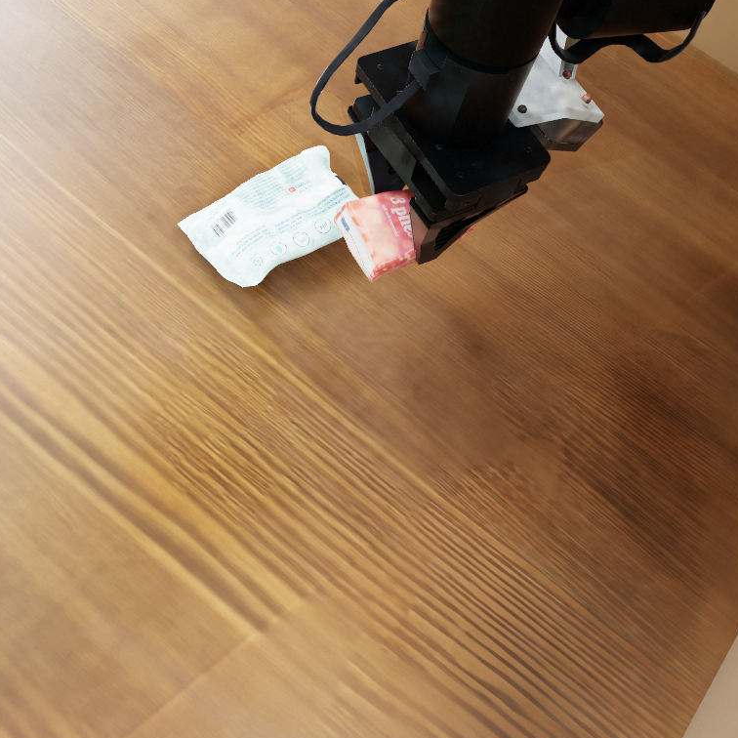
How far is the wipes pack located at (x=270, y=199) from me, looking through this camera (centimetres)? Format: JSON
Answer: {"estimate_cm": 60.8}
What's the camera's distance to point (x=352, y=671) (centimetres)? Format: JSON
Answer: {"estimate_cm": 49.5}
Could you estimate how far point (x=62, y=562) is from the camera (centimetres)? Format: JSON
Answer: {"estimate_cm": 49.5}
